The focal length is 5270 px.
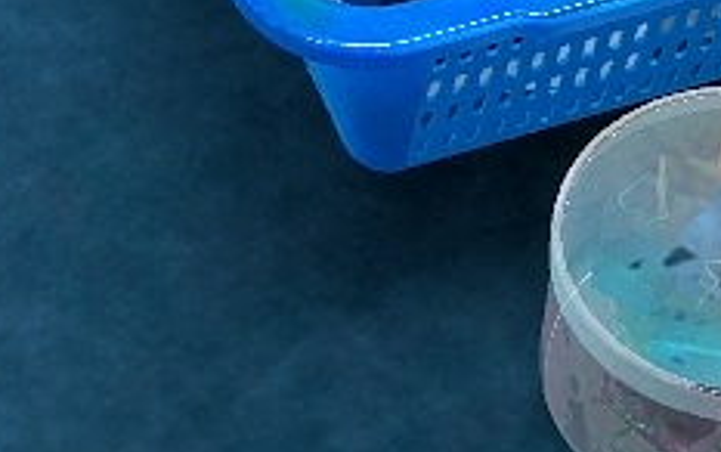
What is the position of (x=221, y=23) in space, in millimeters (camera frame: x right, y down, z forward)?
(-39, -57, 1474)

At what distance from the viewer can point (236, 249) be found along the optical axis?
1.425 metres

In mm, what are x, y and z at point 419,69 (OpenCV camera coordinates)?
(15, -41, 1378)

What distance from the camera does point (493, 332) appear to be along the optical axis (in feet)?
4.627

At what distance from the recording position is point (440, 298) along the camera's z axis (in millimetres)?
1417

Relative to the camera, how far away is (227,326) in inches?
55.47

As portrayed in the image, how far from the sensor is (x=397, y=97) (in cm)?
138.8

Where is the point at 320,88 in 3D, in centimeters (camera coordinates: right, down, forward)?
(-1.1, -3.7, 142.2)

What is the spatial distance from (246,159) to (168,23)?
53mm

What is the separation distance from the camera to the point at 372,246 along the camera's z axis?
4.682 feet

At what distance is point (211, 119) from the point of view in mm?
1452

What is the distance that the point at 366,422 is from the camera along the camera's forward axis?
4.564 feet

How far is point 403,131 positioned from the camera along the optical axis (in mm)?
1409
